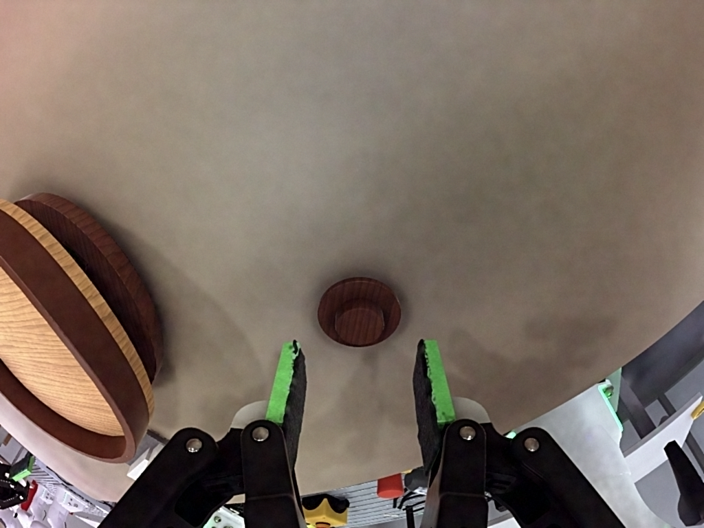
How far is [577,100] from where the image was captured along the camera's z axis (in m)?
0.110

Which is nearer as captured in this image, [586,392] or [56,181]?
[56,181]

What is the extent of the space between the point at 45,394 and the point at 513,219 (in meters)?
0.318

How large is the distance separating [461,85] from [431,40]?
0.022 m

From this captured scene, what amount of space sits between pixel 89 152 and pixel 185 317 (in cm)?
10.7

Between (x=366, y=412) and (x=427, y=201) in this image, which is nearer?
(x=427, y=201)

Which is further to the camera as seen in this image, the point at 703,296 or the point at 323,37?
the point at 703,296

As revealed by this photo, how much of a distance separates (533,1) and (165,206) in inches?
7.61

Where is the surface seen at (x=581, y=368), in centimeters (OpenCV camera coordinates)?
(17.2, 7.8, 19.2)

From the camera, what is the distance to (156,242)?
5.69 inches

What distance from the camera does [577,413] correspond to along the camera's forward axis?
0.303m

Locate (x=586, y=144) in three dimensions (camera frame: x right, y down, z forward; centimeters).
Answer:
(11.3, -5.8, 12.0)

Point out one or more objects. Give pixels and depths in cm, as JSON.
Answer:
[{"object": "plug", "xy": [375, 311], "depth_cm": 13.9}]

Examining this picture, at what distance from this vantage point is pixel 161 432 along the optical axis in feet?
0.763

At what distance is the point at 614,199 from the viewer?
132 mm

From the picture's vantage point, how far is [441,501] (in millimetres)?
57

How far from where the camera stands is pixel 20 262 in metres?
0.077

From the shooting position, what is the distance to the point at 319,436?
220 millimetres
